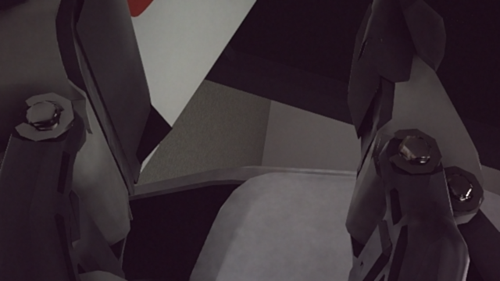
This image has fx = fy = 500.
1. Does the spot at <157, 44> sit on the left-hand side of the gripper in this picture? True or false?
true
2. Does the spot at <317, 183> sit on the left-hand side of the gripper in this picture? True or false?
false
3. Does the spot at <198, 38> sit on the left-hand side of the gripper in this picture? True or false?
true
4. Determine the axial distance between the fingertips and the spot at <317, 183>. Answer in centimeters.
3.9
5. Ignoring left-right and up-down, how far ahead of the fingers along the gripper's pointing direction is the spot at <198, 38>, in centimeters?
10.7
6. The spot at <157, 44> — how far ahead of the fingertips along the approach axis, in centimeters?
6.7
